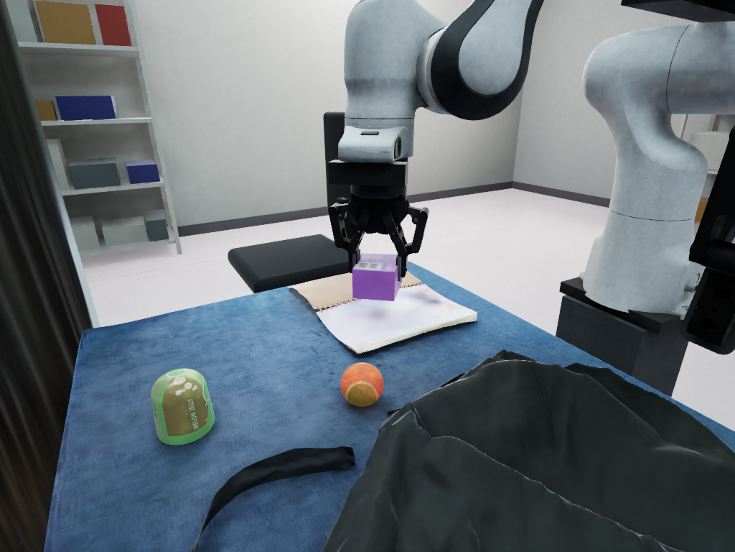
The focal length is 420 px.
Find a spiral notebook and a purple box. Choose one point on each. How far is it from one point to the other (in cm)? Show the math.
Spiral notebook: pixel (432, 311), depth ~ 64.1 cm
Purple box: pixel (366, 284), depth ~ 58.8 cm
Gap in the image plane ~ 10.8 cm
Depth gap = 64.1 - 58.8 = 5.3 cm
Distance = sqrt(gap in the image plane**2 + depth gap**2) = sqrt(10.8**2 + 5.3**2) = 12.0 cm
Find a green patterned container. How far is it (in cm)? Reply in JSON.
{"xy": [201, 415], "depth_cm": 42.0}
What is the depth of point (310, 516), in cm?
34.4
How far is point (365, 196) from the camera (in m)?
0.541
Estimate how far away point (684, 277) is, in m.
0.605
